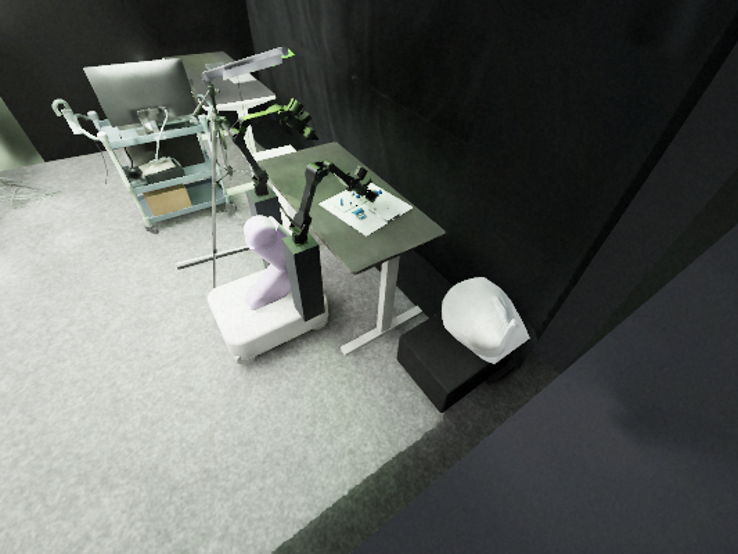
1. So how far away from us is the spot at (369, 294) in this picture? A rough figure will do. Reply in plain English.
I'd say 9 ft.
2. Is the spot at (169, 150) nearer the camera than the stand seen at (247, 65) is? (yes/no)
No
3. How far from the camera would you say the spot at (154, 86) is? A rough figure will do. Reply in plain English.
Depth: 8 ft.
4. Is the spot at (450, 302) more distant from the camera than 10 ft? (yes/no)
No
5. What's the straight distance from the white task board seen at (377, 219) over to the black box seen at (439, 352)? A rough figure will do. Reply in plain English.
roughly 3 ft
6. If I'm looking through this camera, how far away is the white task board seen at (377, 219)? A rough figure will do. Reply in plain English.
Roughly 6 ft.
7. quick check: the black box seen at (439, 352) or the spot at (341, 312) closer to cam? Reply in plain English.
The black box seen at (439, 352).
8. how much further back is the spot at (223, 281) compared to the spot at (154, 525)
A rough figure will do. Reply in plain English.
The spot at (223, 281) is farther by 3 ft.
